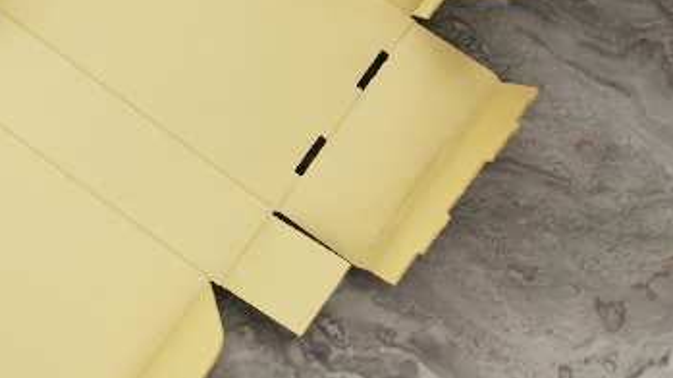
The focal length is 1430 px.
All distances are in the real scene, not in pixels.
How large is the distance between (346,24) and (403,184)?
0.072 meters

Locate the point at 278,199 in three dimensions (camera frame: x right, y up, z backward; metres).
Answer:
(-0.024, -0.004, -0.602)

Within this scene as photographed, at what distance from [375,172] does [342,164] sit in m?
0.014

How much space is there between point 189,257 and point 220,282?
17mm

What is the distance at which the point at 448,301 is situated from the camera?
62.4 cm

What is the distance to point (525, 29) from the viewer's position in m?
0.643

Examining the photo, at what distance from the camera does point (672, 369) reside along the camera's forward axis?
2.106ft

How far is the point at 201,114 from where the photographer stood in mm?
600

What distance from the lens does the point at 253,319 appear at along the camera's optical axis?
1.988ft

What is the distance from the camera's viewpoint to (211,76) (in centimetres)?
60.1

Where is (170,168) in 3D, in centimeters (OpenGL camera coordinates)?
(-7.0, 0.8, -59.7)

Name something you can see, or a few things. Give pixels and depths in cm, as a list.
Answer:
- yellow unfolded box (66, 197): 58.9 cm

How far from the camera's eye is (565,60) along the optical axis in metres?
0.645

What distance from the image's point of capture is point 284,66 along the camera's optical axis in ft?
1.982

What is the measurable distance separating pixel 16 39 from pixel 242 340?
6.24 inches
